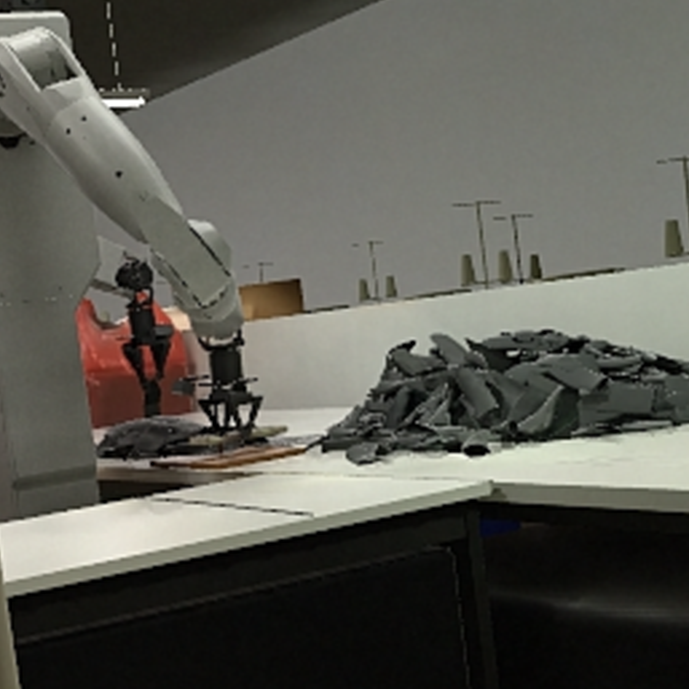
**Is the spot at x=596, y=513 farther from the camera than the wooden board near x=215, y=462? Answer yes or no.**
no

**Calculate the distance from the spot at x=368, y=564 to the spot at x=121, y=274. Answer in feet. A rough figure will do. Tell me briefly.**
About 5 ft, straight-line.

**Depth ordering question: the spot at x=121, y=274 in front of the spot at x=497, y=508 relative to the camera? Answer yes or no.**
no

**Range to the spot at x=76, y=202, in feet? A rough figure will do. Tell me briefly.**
The depth is 9 ft.

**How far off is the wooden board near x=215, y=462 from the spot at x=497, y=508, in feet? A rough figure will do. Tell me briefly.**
About 2 ft apart.

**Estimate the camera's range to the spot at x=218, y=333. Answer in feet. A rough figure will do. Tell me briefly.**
The camera is 9 ft from the spot at x=218, y=333.

